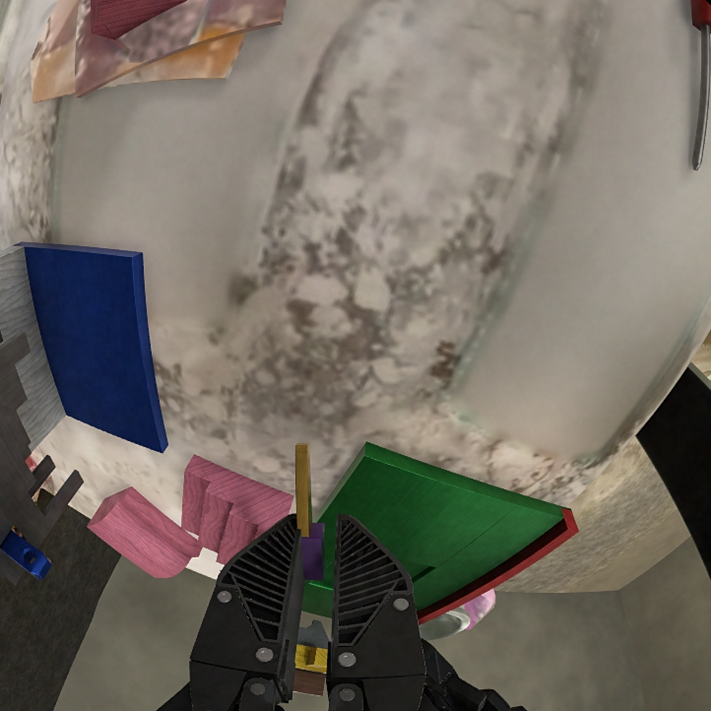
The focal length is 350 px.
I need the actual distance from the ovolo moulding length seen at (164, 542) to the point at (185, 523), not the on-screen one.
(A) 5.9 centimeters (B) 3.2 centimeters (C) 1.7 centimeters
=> A
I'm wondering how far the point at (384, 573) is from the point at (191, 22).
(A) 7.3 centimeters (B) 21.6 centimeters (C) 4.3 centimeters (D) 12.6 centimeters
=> B
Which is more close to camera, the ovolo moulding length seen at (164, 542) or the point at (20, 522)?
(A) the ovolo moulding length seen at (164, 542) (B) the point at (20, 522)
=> B
